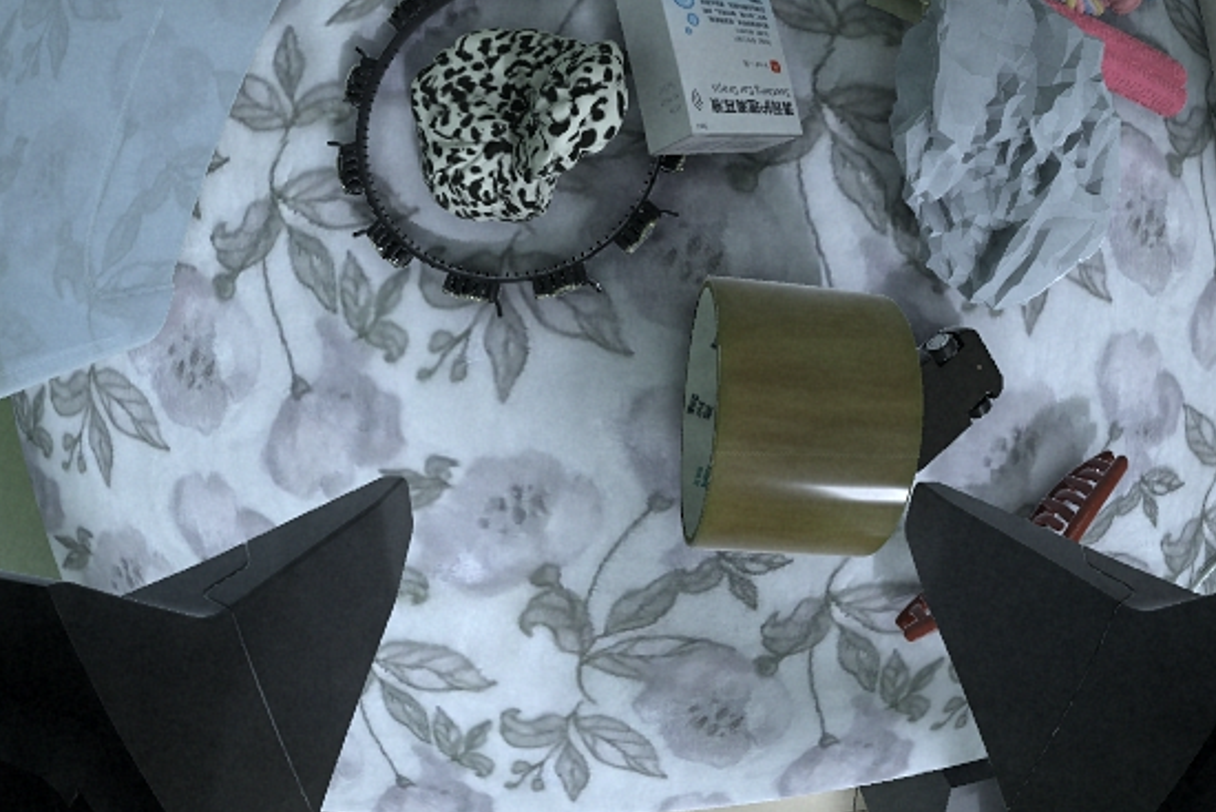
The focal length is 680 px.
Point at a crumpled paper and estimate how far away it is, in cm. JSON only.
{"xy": [1038, 107], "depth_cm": 16.2}
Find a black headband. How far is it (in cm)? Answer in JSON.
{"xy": [354, 91], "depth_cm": 21.3}
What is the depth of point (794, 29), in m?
0.212
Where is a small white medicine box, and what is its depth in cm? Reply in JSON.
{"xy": [704, 54], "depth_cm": 18.1}
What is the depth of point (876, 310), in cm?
17.9
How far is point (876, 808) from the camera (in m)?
0.430
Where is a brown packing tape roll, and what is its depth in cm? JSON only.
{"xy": [803, 366], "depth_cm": 16.8}
